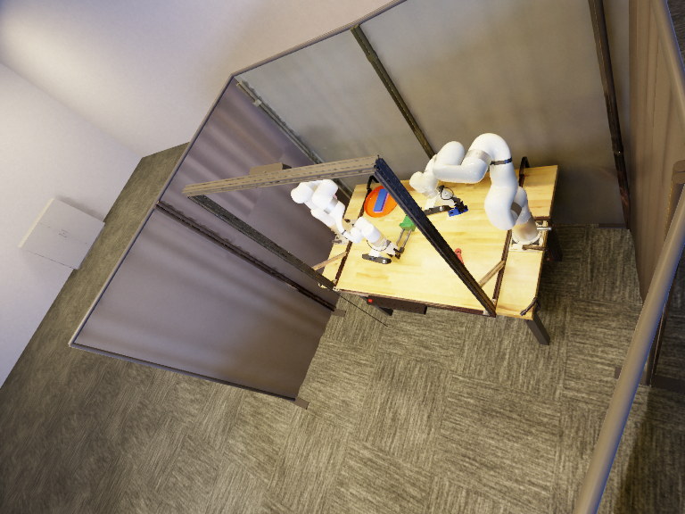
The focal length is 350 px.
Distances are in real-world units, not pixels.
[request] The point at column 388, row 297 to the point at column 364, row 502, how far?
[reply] 4.5 feet
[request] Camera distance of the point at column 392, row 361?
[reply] 8.4 feet
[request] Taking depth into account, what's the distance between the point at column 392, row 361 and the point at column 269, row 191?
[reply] 4.9 feet
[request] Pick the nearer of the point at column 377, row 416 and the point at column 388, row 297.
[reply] The point at column 388, row 297
